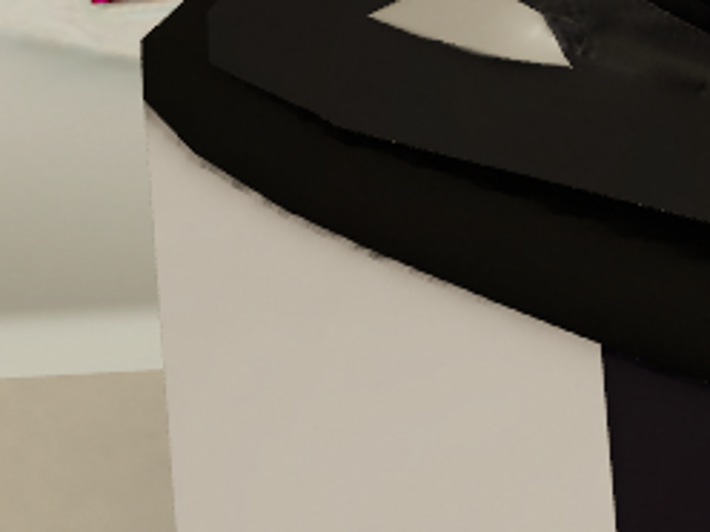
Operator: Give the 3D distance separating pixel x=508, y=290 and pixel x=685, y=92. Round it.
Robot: 15 centimeters
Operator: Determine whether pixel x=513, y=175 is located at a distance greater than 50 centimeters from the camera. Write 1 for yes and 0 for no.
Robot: 1
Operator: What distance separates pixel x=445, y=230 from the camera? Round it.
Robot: 105 centimeters
